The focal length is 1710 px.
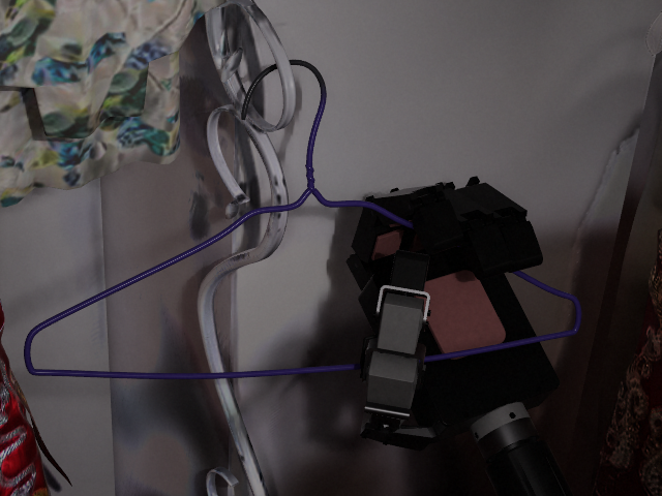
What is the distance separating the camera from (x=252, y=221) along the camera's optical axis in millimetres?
1362

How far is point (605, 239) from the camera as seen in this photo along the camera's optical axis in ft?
5.371

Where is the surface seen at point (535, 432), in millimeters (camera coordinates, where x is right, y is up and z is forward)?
(152, -137, 1274)

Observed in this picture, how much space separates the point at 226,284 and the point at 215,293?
0.031 m

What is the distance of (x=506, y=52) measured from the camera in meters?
1.396

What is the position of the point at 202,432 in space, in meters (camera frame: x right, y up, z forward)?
(-0.119, -0.171, 1.581)

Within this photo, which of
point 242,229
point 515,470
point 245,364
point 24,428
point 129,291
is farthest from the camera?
point 129,291

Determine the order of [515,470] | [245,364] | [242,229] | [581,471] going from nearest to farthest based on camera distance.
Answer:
[515,470], [242,229], [245,364], [581,471]

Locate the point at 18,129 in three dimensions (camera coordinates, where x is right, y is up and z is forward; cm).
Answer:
(-21.1, 8.0, 115.6)

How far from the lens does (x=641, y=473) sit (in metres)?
1.341

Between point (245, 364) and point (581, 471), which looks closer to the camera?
point (245, 364)

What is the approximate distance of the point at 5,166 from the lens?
3.827ft

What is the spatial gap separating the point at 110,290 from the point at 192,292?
0.303 m

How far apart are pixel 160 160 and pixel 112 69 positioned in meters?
0.129

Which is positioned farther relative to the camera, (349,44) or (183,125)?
(183,125)

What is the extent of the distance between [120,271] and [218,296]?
24.3cm

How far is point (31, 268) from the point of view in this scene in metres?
1.639

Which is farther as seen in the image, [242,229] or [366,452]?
[366,452]

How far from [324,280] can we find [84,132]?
385mm

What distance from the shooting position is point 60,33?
1064 millimetres

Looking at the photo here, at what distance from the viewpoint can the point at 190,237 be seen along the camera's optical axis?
4.747 ft

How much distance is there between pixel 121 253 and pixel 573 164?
43.4 cm

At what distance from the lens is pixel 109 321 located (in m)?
1.733
